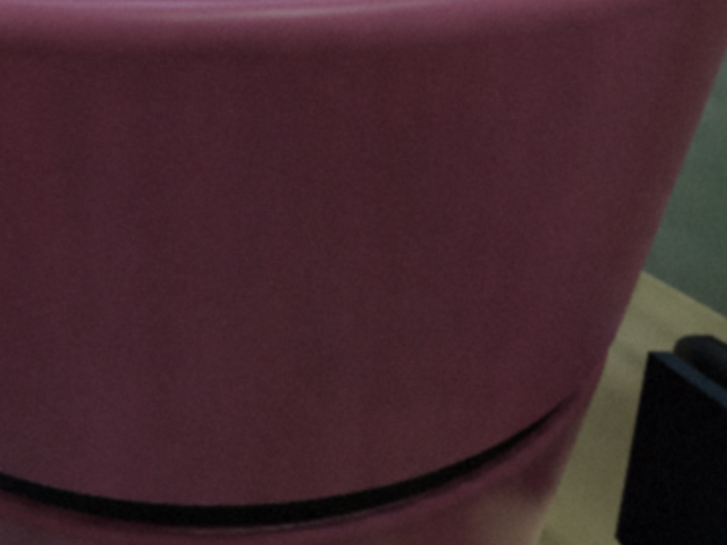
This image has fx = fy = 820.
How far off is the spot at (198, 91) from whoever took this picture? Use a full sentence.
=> The spot at (198, 91) is at a depth of 2.9cm.
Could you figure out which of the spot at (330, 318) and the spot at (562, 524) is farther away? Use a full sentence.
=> Seen from the camera, of the spot at (330, 318) and the spot at (562, 524) the further one is the spot at (562, 524).
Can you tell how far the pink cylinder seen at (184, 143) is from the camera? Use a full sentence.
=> The pink cylinder seen at (184, 143) appears at a camera distance of 3.0cm.
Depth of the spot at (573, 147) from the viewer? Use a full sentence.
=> The spot at (573, 147) lies at roughly 3.7cm from the camera.
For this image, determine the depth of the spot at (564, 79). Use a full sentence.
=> The spot at (564, 79) sits 3.4cm from the camera.
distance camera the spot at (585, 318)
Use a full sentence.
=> In camera coordinates, the spot at (585, 318) has a depth of 4.7cm.
